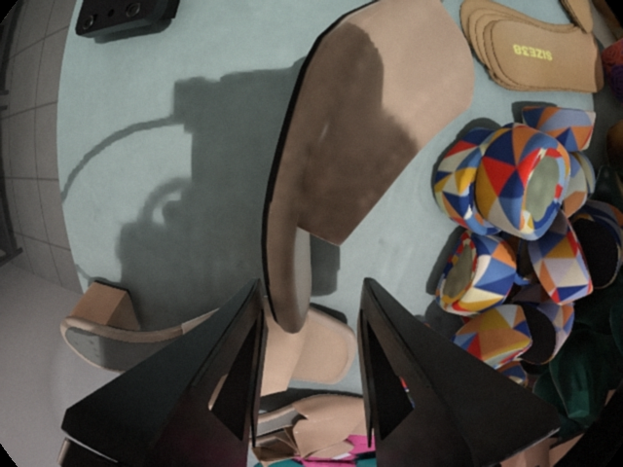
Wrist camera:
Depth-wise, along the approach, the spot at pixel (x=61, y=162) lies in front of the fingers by 75 millimetres.
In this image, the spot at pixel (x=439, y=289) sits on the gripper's right.
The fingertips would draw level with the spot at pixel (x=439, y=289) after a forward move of 50 millimetres.
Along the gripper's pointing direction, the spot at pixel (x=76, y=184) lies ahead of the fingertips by 72 millimetres.
